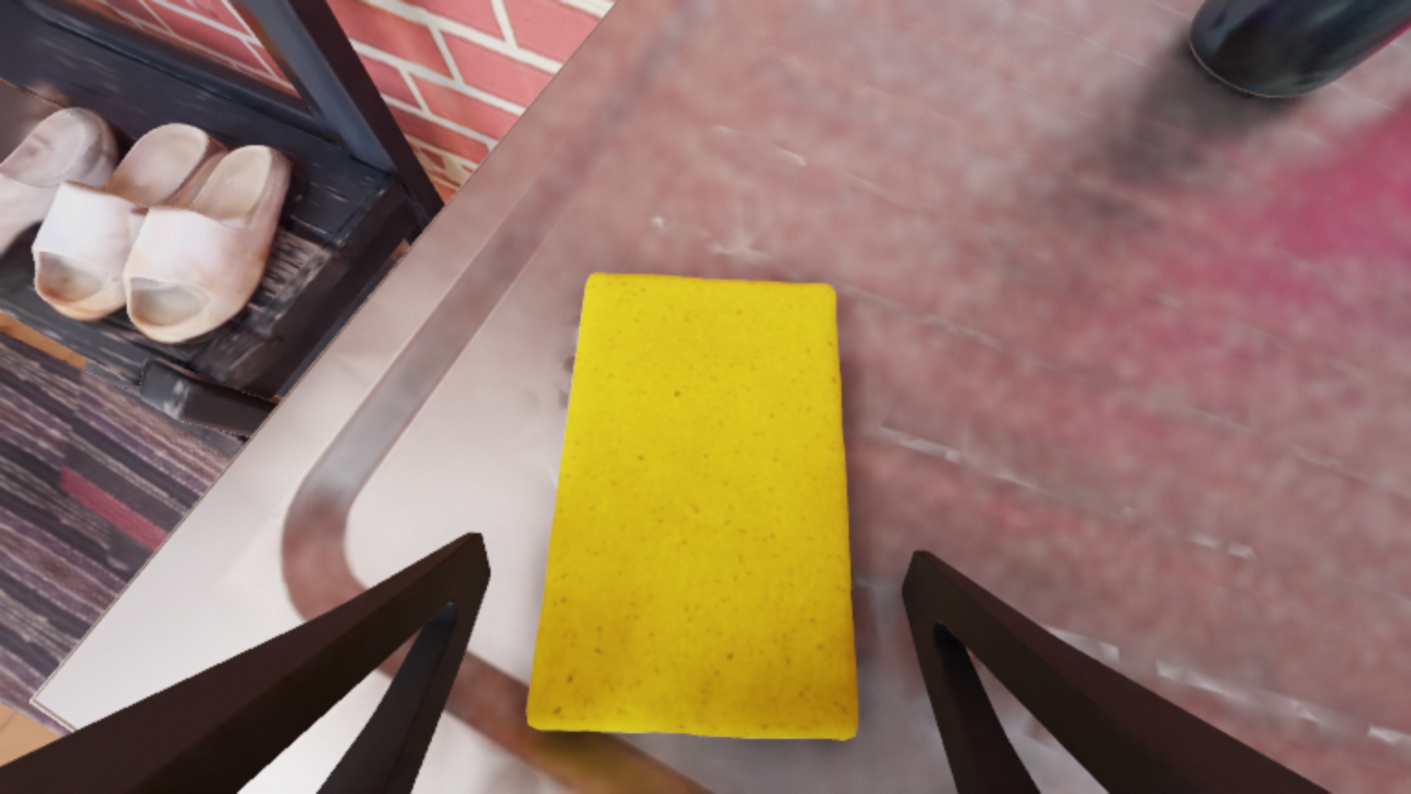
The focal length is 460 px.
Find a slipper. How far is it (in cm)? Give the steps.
Pixel: (241, 219)
Edges: (160, 336), (253, 145)
Span in pixels = √((253 - 160)² + (336 - 145)²) = 212 px
Physical span ≈ 26.8 cm
Distance = focal length × physical span / span in pixels = 460 × 26.8 / 212 = 58.2 cm
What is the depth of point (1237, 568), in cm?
13.0
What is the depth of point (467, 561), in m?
0.10
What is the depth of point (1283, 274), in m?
0.16
